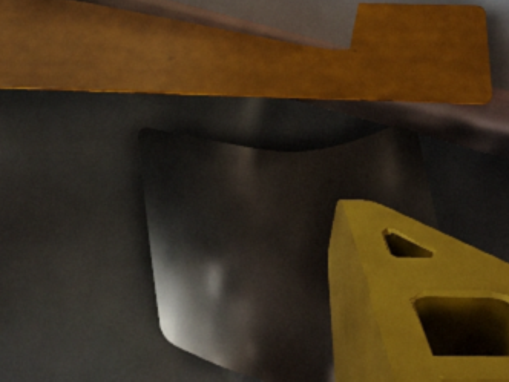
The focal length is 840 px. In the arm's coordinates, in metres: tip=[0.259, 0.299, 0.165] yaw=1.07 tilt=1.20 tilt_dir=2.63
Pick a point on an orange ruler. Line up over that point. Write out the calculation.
Orange ruler: at (445, 71)
Where the gripper would land: (153, 334)
Offset right in the picture ≈ 0.066 m
Offset up in the picture ≈ 0.052 m
Picture right, in the arm's axes = (cos(yaw), sin(yaw)) = (cos(1.07), sin(1.07)) = (0.480, 0.877)
Picture up, in the arm's axes = (-sin(yaw), cos(yaw)) = (-0.877, 0.480)
Move = offset right × picture right + offset up × picture up = 0.066 × (0.480, 0.877) + 0.052 × (-0.877, 0.480) = (-0.014, 0.083) m
New position = tip + move = (0.259, 0.299) + (-0.014, 0.083) = (0.245, 0.382) m
Distance to move = √((-0.014)² + 0.083²) = 0.084 m
Lined up to begin with (within 0.02 m)? 0.084 ≥ 0.02, so no
